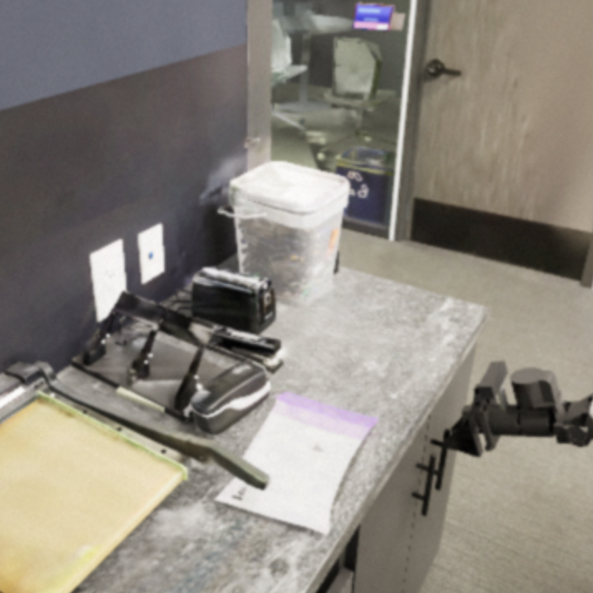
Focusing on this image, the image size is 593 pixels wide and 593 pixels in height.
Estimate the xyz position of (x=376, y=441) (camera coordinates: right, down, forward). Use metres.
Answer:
(0.129, 0.236, 1.136)

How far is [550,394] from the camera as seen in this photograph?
119.7cm

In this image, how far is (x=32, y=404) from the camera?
3.626 ft

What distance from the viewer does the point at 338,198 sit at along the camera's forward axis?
144.4cm

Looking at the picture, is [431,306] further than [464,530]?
No

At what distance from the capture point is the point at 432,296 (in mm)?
1550

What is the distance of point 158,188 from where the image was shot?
137.2cm

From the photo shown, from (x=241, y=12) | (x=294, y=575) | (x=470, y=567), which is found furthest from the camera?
(x=470, y=567)

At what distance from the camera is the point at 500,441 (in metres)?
2.43

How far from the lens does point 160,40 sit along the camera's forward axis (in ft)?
4.12

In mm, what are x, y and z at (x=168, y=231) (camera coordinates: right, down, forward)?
(-272, -138, 1441)

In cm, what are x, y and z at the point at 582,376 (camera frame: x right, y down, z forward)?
(112.3, 31.2, 277.1)

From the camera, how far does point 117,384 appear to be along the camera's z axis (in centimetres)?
121.9

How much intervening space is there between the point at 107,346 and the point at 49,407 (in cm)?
23.5

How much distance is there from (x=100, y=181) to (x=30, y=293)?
0.24 metres

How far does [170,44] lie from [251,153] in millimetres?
412

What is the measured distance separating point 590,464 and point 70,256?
6.219 feet

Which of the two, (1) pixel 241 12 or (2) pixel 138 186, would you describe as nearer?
(2) pixel 138 186

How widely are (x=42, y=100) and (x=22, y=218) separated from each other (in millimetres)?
191

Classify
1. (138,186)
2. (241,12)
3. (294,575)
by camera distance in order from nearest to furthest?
(294,575) < (138,186) < (241,12)

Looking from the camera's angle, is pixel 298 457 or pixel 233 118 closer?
pixel 298 457

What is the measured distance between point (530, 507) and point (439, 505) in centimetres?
61.9

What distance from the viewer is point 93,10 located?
1097 millimetres
